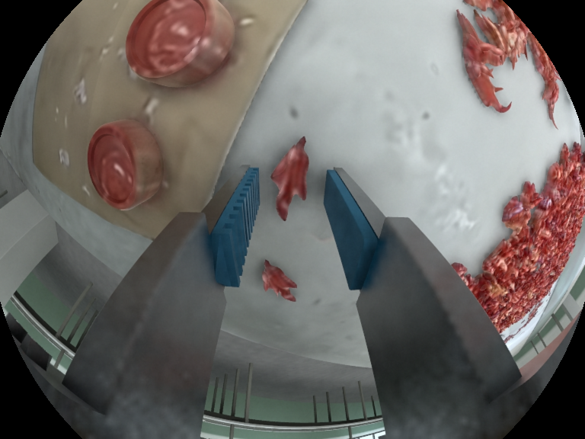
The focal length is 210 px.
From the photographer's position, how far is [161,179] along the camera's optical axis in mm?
81

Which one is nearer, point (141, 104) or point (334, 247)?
point (141, 104)

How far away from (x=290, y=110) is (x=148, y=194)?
0.230 ft

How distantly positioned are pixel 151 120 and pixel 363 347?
24.5 centimetres

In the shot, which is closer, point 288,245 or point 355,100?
point 355,100

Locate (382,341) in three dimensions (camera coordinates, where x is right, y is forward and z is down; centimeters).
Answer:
(1.7, 3.3, 2.3)

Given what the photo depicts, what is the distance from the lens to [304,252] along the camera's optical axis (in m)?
0.110

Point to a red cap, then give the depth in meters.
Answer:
[183,50], 0.046 meters

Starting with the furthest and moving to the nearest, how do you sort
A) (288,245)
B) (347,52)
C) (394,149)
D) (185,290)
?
(288,245)
(394,149)
(347,52)
(185,290)

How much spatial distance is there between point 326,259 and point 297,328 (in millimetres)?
76

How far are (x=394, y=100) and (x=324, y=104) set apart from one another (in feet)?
0.100

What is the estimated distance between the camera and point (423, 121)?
0.245 feet

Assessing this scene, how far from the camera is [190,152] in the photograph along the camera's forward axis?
0.257 ft

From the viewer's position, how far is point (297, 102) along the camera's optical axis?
0.073m

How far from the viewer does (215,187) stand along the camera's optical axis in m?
0.087

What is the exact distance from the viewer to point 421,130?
0.077 meters

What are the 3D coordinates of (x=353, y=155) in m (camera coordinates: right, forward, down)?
(0.026, 0.084, -0.027)

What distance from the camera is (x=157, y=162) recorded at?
74 mm
